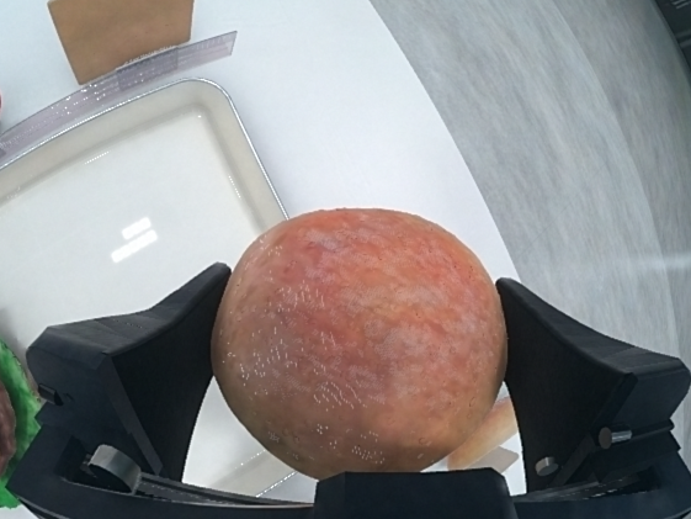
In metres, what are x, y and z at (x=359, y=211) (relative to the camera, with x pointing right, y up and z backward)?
(0.004, 0.016, -0.118)

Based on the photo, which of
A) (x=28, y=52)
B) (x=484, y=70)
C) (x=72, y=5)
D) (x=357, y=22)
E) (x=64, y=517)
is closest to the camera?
(x=64, y=517)

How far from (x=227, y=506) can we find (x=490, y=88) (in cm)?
172.4

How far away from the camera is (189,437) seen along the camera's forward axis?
0.091 meters

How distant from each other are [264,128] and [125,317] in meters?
0.194

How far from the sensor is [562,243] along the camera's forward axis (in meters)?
1.523

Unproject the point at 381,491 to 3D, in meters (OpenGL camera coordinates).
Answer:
(0.003, -0.021, -0.029)

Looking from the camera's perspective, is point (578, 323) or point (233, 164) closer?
point (578, 323)

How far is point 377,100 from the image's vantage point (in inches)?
11.14

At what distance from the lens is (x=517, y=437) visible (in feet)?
1.045

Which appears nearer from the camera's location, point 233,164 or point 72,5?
point 72,5

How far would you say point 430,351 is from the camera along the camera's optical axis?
0.293 ft

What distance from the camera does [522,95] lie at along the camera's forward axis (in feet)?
4.985

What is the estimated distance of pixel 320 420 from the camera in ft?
0.268

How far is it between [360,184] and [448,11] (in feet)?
5.310

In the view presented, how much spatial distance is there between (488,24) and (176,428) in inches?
79.30

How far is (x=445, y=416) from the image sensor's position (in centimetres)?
8.6
